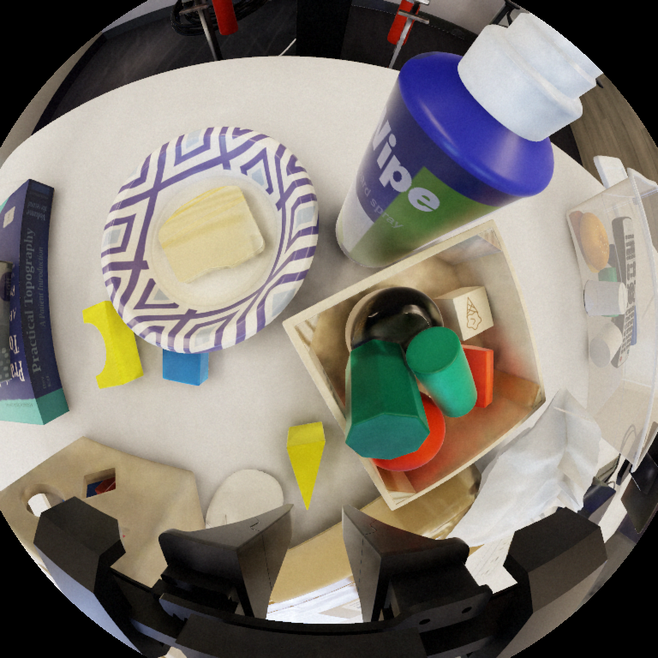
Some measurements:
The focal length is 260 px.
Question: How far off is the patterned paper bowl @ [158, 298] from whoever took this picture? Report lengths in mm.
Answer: Around 151 millimetres

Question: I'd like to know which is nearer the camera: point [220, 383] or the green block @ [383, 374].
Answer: The green block @ [383, 374]

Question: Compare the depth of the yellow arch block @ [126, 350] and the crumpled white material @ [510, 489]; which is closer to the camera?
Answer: The crumpled white material

